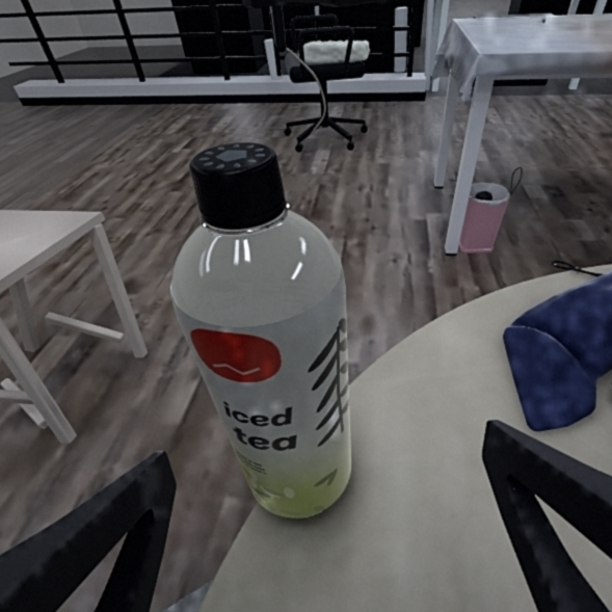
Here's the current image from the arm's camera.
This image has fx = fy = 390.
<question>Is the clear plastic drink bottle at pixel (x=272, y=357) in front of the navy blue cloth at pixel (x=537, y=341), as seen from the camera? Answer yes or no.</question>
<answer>yes</answer>
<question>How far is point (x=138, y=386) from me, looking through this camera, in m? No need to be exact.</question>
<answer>1.32 metres</answer>
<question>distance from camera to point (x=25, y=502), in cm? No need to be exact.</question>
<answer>105 centimetres</answer>
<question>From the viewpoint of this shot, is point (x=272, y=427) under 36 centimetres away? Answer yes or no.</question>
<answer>yes</answer>
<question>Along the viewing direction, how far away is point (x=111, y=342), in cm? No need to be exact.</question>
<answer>149 centimetres</answer>
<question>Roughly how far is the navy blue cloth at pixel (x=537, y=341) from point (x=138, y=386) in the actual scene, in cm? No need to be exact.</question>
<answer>126 centimetres</answer>
